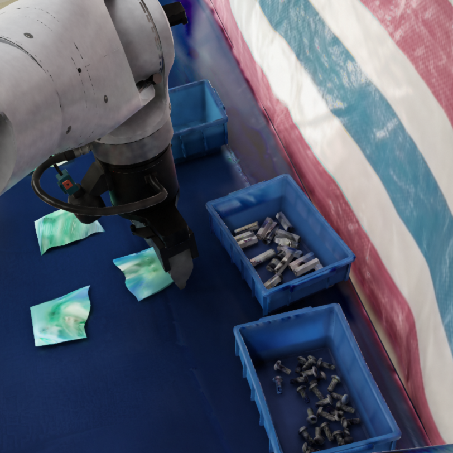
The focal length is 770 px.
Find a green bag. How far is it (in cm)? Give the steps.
Pixel: (53, 324)
Edge pixels: (32, 322), (89, 311)
Size in pixels = sqrt((89 - 32)^2 + (322 - 311)^2) = 58 px
True size ≈ 5.9 cm
Depth = focal length * true size / size in pixels = 770 * 5.9 / 58 = 78.3 cm
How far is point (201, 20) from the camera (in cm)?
117.2
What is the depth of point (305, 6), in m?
0.84
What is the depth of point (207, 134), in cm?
91.7
